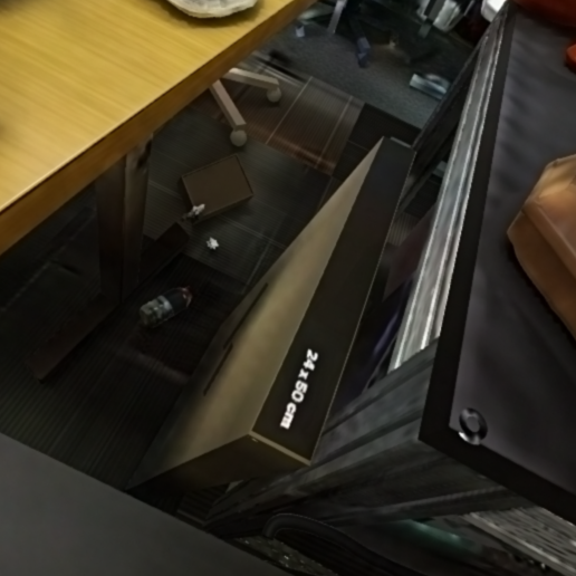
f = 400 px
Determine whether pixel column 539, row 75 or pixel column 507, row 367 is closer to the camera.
Pixel column 507, row 367
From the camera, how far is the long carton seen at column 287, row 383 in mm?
299 millimetres
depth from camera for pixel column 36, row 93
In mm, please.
249 millimetres
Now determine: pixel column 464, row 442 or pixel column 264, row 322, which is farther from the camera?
Pixel column 264, row 322
